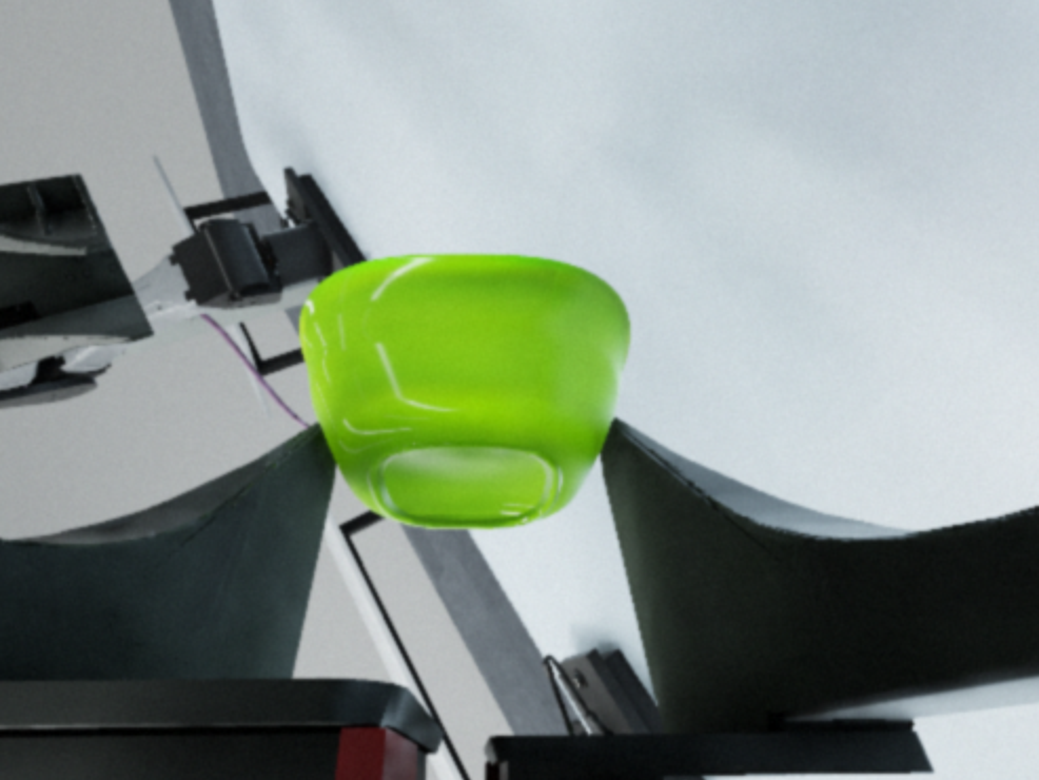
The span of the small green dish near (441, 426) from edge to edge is 78 mm.
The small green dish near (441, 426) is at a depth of 119 mm.
